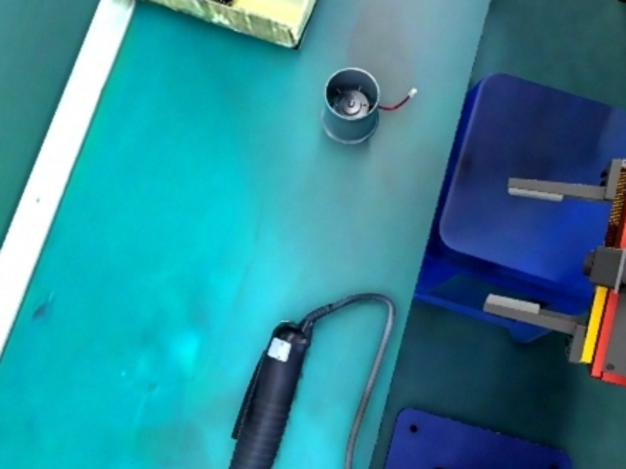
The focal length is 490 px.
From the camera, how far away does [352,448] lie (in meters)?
0.45

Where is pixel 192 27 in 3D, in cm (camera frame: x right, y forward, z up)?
(-12.6, 54.5, 21.9)

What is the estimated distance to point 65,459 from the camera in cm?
46.4

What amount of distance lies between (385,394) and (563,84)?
1.17 meters

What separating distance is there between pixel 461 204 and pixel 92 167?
509 mm

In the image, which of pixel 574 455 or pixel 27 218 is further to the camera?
pixel 574 455

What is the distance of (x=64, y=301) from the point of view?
1.616 ft

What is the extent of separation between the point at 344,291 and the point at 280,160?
14.9 cm

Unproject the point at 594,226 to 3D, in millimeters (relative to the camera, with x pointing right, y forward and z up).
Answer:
(437, 737, 12)

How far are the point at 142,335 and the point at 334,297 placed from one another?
0.614 feet

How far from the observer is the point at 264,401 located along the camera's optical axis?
433 millimetres

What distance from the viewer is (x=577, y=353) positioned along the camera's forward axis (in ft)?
1.04

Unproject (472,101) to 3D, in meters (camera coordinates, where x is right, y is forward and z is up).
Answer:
(0.260, 0.792, 0.216)

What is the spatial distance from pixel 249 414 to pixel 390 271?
0.612 feet

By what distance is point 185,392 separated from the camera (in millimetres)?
471

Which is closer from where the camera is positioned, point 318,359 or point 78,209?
point 318,359

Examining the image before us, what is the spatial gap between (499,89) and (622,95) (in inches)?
28.79

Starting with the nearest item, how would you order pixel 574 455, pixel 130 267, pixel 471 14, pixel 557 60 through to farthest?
pixel 130 267 < pixel 471 14 < pixel 574 455 < pixel 557 60

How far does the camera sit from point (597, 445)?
3.639 ft

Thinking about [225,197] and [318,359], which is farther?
[225,197]

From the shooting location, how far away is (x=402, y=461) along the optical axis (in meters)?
1.11

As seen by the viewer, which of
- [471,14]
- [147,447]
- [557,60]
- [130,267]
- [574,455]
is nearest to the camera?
[147,447]

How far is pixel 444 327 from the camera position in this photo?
118.0 centimetres
